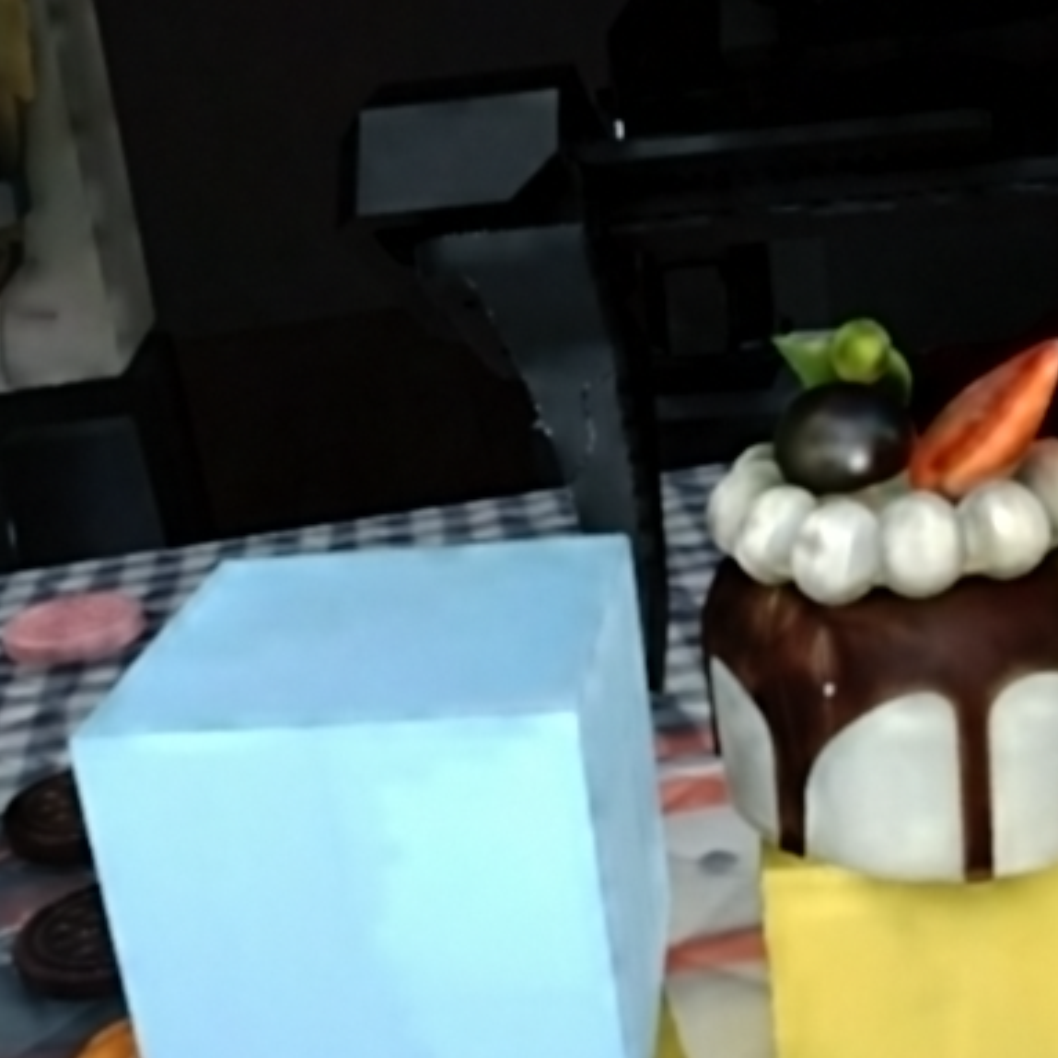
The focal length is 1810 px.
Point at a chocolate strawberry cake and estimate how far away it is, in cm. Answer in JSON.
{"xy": [899, 545], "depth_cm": 24.9}
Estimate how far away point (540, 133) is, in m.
0.284
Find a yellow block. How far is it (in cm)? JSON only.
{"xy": [1034, 1040], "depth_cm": 27.7}
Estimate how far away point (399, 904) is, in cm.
21.1
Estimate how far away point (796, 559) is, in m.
0.256
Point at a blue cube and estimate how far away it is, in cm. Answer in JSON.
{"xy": [437, 984], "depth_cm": 21.4}
